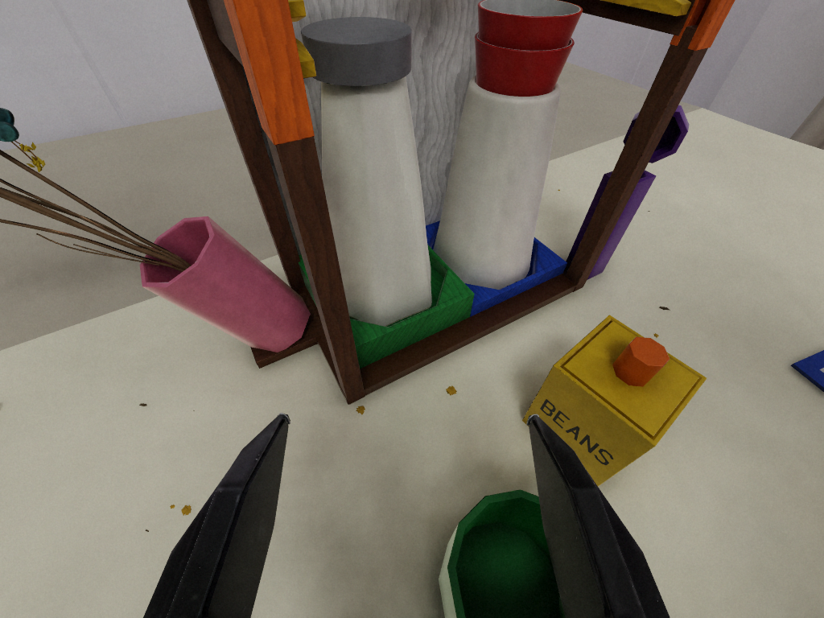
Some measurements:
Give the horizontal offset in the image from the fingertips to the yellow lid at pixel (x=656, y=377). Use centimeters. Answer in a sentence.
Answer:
The lateral shift required before the jaws line up with the yellow lid at pixel (x=656, y=377) is 11.8 cm to the right.
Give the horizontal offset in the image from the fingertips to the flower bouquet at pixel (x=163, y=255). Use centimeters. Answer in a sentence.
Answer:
The lateral shift required before the jaws line up with the flower bouquet at pixel (x=163, y=255) is 13.8 cm to the left.
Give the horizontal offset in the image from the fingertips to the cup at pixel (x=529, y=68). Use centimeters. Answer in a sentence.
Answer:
The lateral shift required before the jaws line up with the cup at pixel (x=529, y=68) is 6.0 cm to the right.
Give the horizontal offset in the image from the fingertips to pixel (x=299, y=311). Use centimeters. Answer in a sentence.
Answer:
The lateral shift required before the jaws line up with pixel (x=299, y=311) is 7.9 cm to the left.
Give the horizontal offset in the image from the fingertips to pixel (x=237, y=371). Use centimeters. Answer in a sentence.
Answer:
The lateral shift required before the jaws line up with pixel (x=237, y=371) is 12.3 cm to the left.
